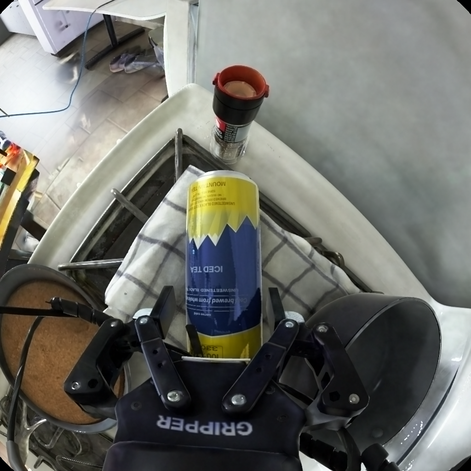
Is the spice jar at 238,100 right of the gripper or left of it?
The spice jar at 238,100 lies to the gripper's right.

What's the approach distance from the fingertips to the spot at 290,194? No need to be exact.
The spot at 290,194 lies ahead of the gripper tips, along the gripper axis, by 0.12 m.

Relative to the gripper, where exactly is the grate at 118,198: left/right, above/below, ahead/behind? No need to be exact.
To bring the fingertips to the grate at 118,198, the gripper must move 0.10 m to the left, 0.07 m up and 0.05 m forward.

